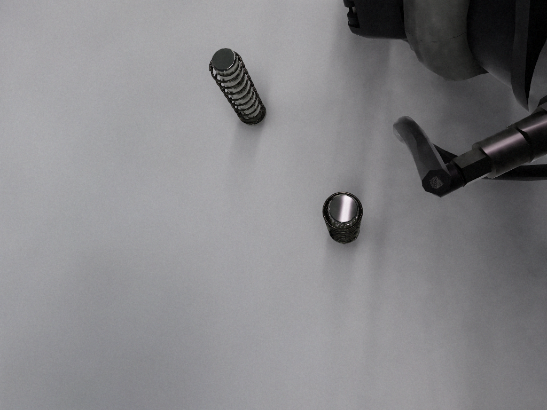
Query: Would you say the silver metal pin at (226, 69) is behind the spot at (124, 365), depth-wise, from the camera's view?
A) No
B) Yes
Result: A
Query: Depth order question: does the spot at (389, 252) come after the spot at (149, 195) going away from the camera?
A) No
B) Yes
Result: A
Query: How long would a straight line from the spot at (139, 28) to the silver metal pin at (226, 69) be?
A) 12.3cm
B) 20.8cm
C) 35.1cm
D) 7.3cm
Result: A
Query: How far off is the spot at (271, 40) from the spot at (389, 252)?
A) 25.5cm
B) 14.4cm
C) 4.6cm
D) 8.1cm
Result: B
